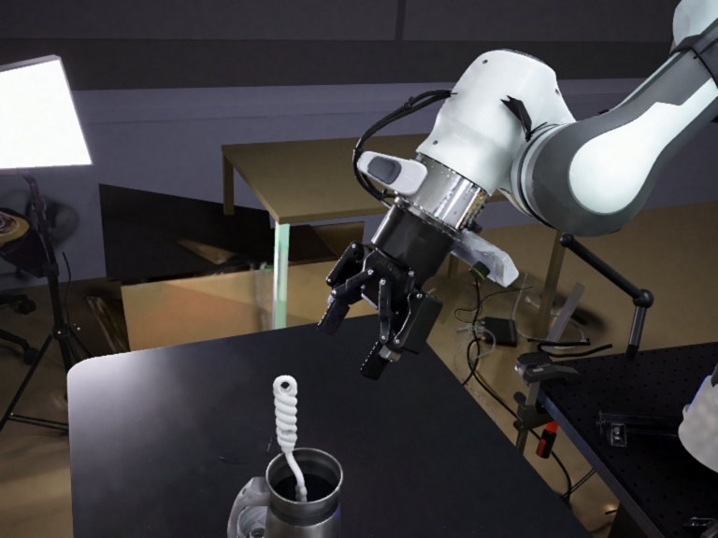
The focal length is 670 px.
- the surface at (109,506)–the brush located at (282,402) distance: 42.5 cm.
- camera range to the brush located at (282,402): 70.1 cm.
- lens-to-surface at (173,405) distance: 115.7 cm.
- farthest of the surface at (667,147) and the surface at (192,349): The surface at (192,349).
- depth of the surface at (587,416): 113.3 cm.
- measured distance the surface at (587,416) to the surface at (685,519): 22.9 cm.
